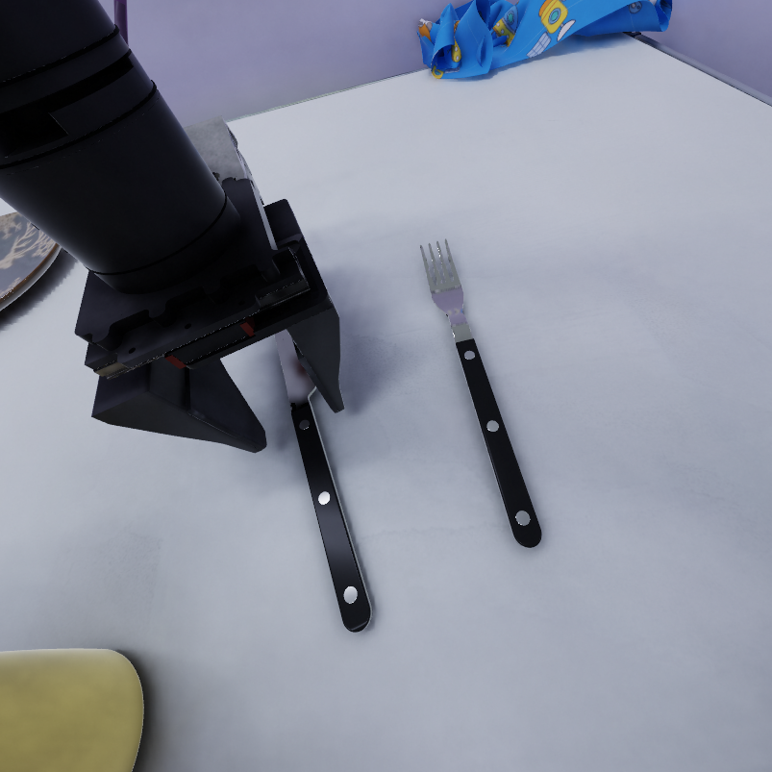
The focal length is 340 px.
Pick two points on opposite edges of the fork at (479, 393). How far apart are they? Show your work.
Physical span: about 17.3 cm
Endpoints: (444, 283), (530, 547)
Apparent span = sqrt((530 - 444)^2 + (547 - 283)^2) = 278 px
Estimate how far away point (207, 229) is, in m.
0.122
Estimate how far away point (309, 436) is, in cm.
20.2
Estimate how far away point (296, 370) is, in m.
0.234
